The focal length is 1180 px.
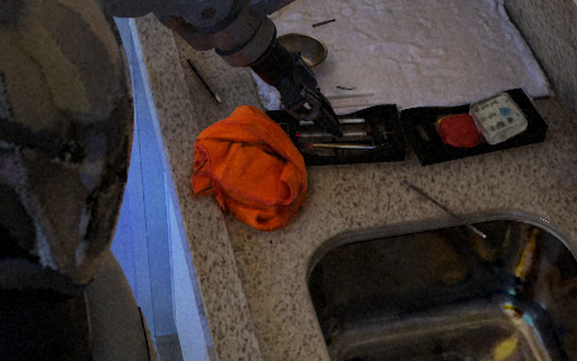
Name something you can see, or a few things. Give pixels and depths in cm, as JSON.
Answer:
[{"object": "small rounded container", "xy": [509, 120], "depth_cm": 154.9}, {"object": "orange cloth", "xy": [223, 157], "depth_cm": 145.3}, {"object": "small red case", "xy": [461, 128], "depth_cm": 156.0}, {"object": "black tray", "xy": [394, 143], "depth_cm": 154.0}]

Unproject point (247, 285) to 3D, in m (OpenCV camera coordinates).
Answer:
(-0.049, 0.124, 1.394)

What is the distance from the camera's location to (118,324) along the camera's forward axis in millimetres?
785

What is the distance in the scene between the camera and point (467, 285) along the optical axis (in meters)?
1.58

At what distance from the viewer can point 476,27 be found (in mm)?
1769

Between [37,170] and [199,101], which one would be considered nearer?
[37,170]

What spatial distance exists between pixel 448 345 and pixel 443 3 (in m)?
0.55

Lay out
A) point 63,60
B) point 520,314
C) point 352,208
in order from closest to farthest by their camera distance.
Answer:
1. point 63,60
2. point 352,208
3. point 520,314

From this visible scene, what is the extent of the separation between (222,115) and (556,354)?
0.55 metres

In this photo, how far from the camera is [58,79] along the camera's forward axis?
23.00 inches

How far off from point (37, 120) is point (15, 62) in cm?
3.2

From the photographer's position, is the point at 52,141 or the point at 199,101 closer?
the point at 52,141

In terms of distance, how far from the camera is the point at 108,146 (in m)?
0.63

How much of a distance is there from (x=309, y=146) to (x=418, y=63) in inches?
9.65

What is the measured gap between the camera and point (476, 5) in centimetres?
180.6

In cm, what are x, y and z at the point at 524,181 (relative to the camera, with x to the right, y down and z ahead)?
(30.8, 0.2, 153.7)

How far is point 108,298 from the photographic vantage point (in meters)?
0.80

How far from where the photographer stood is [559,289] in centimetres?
151.3
